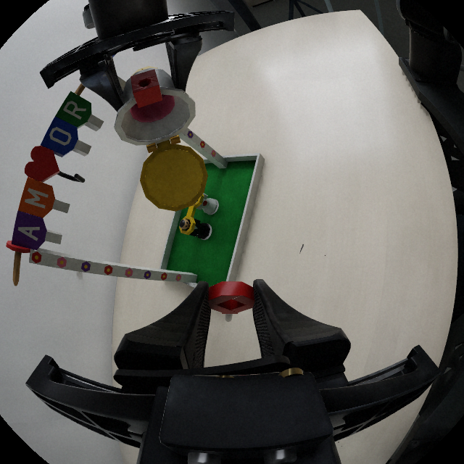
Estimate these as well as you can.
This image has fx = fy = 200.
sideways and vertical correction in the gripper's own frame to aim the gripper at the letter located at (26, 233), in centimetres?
19.7 cm to the left, then 3.4 cm up
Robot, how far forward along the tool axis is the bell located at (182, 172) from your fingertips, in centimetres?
Approx. 10.9 cm
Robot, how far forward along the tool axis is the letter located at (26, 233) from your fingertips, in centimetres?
Approx. 1.7 cm
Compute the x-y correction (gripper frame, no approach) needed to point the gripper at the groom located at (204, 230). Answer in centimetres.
4.3 cm to the left, then 2.9 cm down
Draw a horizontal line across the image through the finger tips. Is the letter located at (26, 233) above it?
Yes
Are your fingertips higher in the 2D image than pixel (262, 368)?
Yes
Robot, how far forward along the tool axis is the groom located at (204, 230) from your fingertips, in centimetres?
Approx. 22.8 cm
